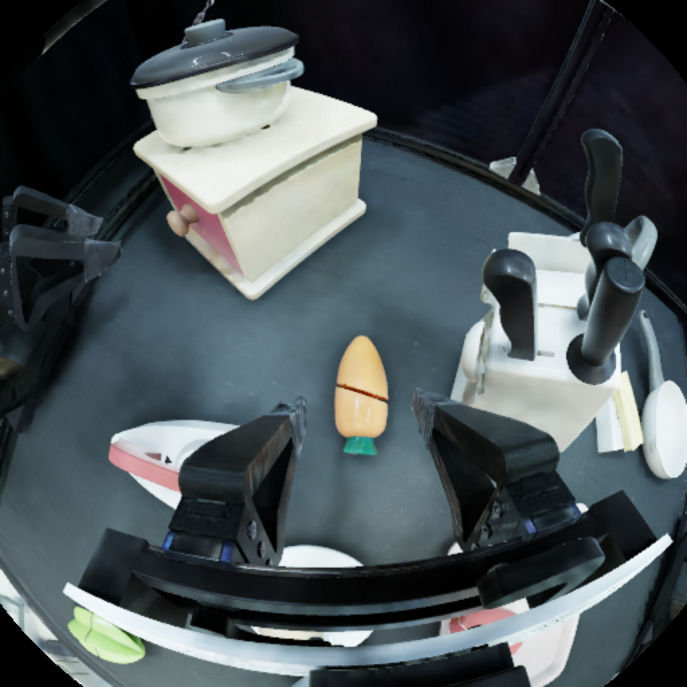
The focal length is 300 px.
> What advance is still needed to bring the fingertips level with the frying pan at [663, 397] in inches?
approx. 1.4 inches
> How far sideways must you move the gripper to be aligned with the toy box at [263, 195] in inches?
left: 2.3 inches
> The white pot at [252, 87]: nearer than 3 inches to the end effector's fingertips?
nope
> Where does the frying pan sit laterally compared with the fingertips in inches?
right: 15.9 inches
